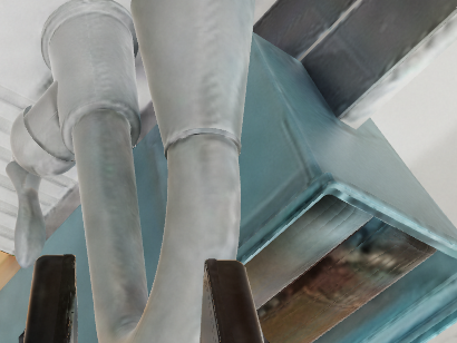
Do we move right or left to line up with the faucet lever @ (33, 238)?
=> Left!
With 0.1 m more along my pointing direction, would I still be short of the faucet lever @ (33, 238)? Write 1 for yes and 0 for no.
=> 1
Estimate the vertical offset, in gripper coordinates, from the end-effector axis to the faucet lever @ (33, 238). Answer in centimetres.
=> Move the gripper 9.2 cm down.
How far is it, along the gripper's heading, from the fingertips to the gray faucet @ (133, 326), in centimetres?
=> I'd say 6.8 cm.
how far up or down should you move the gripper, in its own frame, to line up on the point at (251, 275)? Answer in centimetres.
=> The gripper should go 7.7 cm down.
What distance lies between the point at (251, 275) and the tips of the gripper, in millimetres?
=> roughly 146 mm
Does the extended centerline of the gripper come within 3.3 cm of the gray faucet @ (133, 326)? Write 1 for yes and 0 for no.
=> 0
